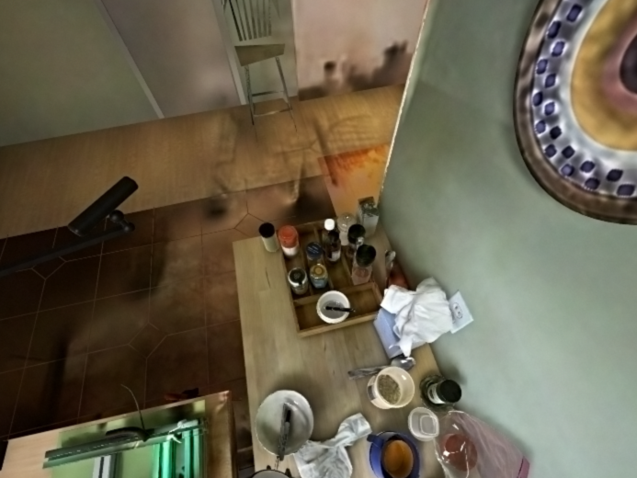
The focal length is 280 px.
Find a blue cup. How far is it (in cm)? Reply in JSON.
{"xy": [375, 449], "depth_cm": 62.8}
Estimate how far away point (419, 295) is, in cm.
65.4
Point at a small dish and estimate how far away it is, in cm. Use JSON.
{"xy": [424, 381], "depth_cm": 74.2}
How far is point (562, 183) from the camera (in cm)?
31.4
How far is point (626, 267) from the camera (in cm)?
29.2
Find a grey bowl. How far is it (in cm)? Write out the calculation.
Position in the image: (271, 438)
Edge pixels: (255, 422), (313, 422)
Span in the image = 313 − 255 = 58 px
Real span ≈ 14.1 cm
Distance = focal length × real span / span in the image = 280 × 14.1 / 58 = 68.1 cm
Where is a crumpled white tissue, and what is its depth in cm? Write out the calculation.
Position in the image: (428, 304)
Edge pixels: (395, 321), (450, 310)
Span in the image = √((450 − 395)² + (321 − 310)²) = 56 px
Real span ≈ 12.9 cm
Distance = focal length × real span / span in the image = 280 × 12.9 / 56 = 64.5 cm
